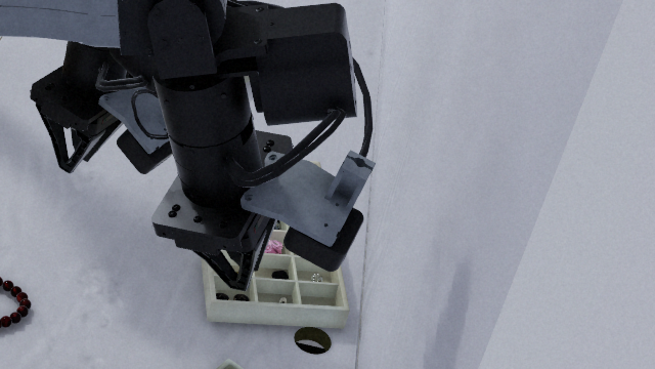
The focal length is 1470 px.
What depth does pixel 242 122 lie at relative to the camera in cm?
95.0

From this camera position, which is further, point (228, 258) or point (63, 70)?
point (228, 258)

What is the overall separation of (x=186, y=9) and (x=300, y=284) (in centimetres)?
58.9

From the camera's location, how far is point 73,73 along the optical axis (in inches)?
51.79

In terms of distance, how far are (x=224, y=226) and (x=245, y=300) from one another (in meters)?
0.433

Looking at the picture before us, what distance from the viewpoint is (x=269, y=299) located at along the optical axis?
141.6 centimetres

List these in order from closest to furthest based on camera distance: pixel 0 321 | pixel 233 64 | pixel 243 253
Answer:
pixel 233 64
pixel 243 253
pixel 0 321

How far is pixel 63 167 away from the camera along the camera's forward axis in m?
1.399

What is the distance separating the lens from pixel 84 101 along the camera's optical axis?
1322 millimetres

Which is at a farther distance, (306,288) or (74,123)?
(306,288)

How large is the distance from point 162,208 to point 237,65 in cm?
12.8

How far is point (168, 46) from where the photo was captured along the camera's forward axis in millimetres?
884

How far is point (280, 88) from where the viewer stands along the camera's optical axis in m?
0.919

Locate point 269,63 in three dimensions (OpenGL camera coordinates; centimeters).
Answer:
(-3.6, 7.6, -91.7)

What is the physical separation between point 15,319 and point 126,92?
22.6cm

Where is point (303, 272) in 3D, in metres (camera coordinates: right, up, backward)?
(-0.024, -0.087, -1.458)

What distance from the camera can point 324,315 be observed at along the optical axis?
1395 millimetres

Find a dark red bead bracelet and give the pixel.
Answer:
[24,299]
